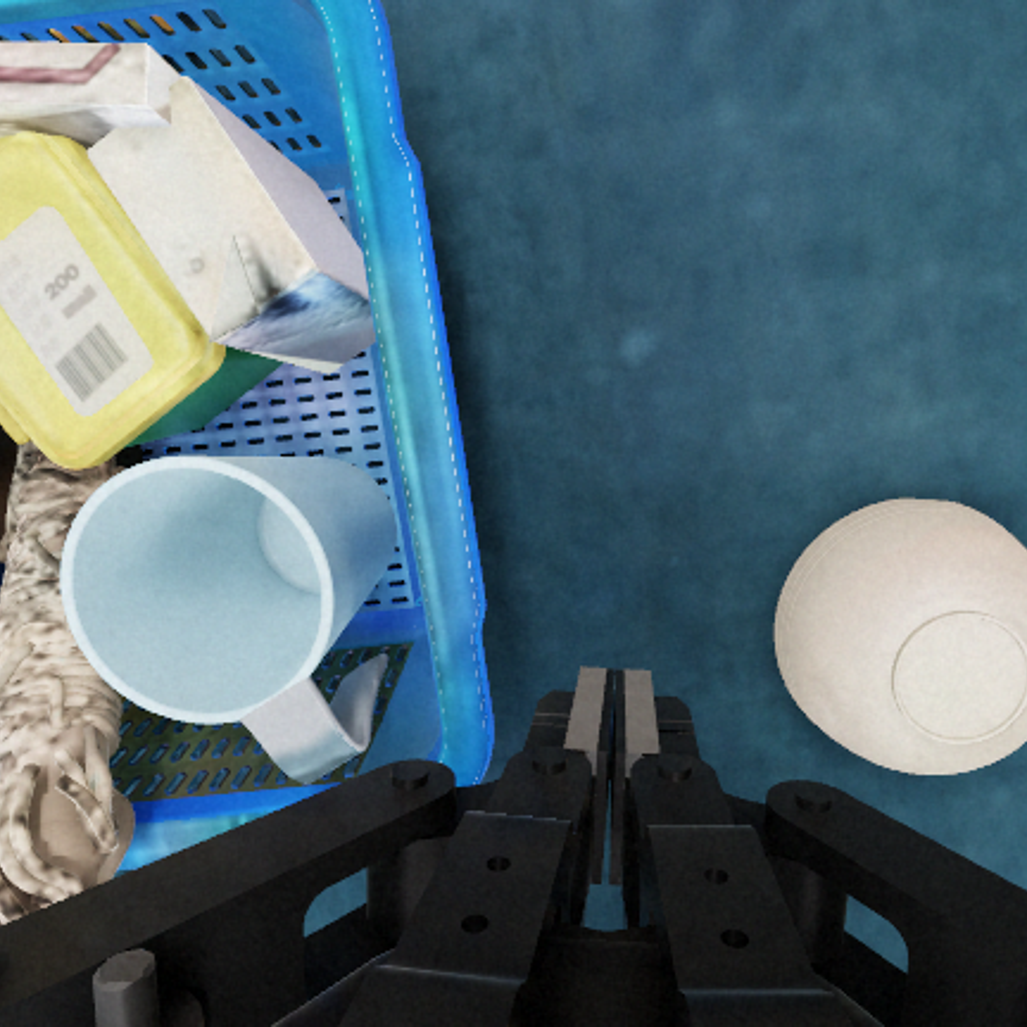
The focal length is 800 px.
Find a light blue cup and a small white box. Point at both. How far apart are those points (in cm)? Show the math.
Light blue cup: at (279, 538), depth ~ 33.4 cm
Small white box: at (279, 284), depth ~ 23.7 cm
Gap in the image plane ~ 8.8 cm
Depth gap = 33.4 - 23.7 = 9.7 cm
Distance = sqrt(gap in the image plane**2 + depth gap**2) = sqrt(8.8**2 + 9.7**2) = 13.1 cm
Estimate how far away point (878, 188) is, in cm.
31.0
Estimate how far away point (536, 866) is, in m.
0.081
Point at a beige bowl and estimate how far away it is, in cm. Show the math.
Location: (971, 662)
Opposite edges: (827, 733), (1018, 542)
Size in the image = sqrt((1018 - 827)**2 + (733 - 542)**2) = 270 px
Actual size ~ 10.3 cm
Distance from the camera = focal length * actual size / size in the image = 800 * 10.3 / 270 = 30.5 cm
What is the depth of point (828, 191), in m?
0.311
